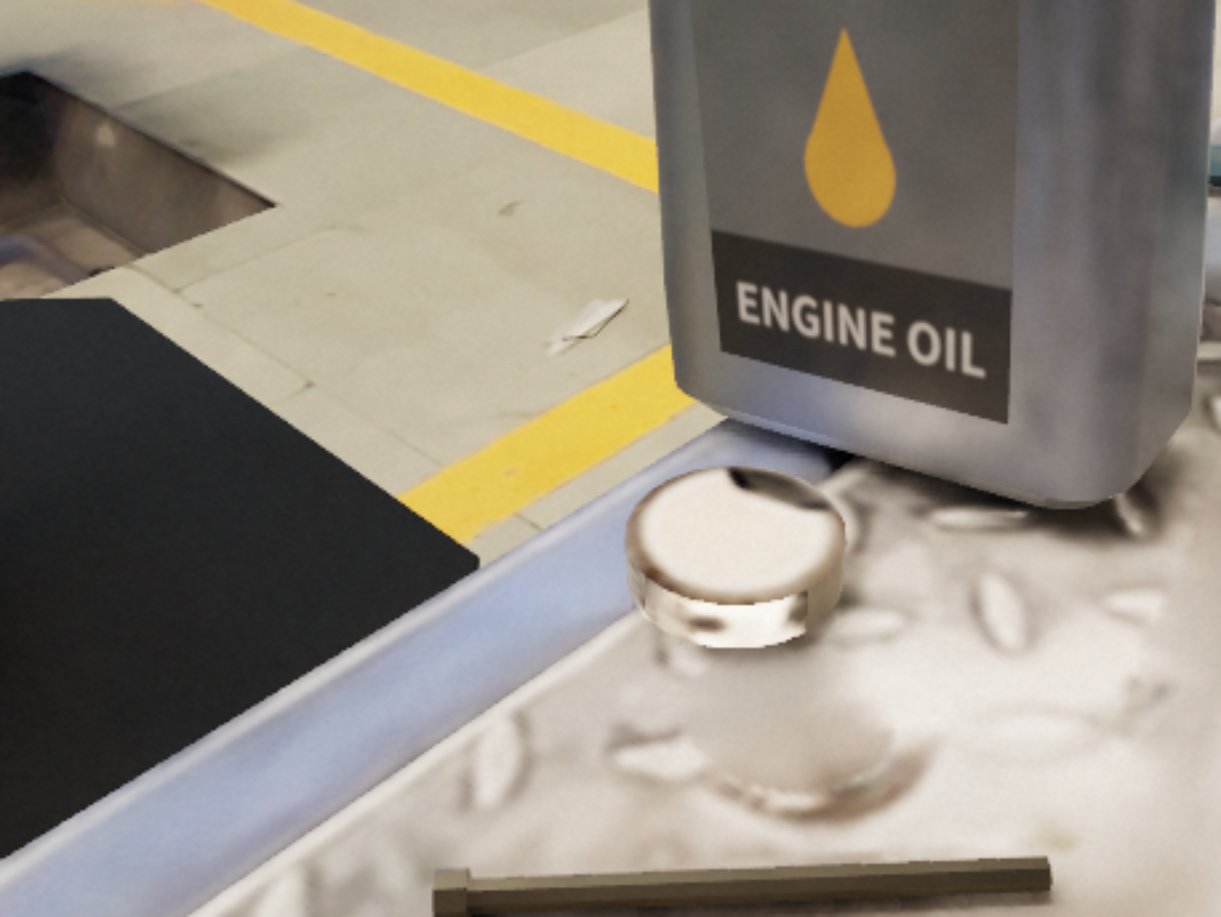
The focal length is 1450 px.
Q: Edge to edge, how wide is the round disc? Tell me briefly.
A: The breadth of the round disc is about 4.2 centimeters.
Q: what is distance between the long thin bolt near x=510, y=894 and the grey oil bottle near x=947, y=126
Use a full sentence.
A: Taking depth into account, the long thin bolt near x=510, y=894 and the grey oil bottle near x=947, y=126 are 15.4 centimeters apart.
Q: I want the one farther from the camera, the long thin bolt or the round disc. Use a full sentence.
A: Between the long thin bolt and the round disc, the one lying at greater depth is the round disc.
